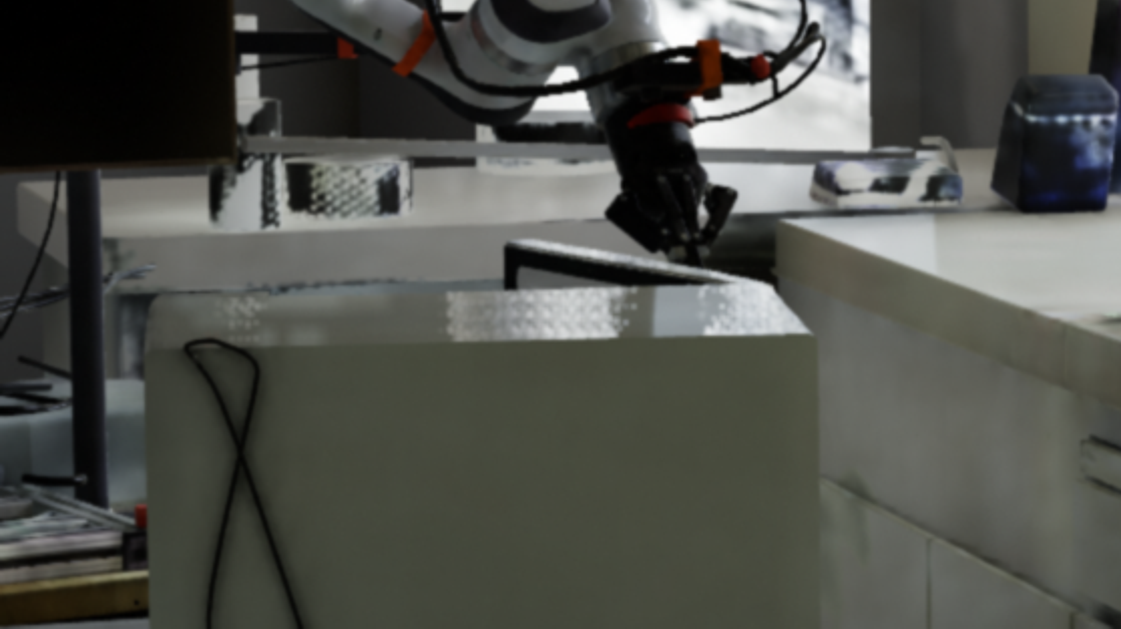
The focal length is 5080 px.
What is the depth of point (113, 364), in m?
5.708
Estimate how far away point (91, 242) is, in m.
4.895
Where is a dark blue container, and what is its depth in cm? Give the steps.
Location: (1029, 173)
Edge pixels: (1047, 212), (1062, 74)
Size in pixels = sqrt((1062 - 1047)**2 + (212 - 74)**2) = 139 px
True size ~ 15.9 cm
Distance = focal length * true size / size in pixels = 5080 * 15.9 / 139 = 581.1 cm
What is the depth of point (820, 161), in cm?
602.1
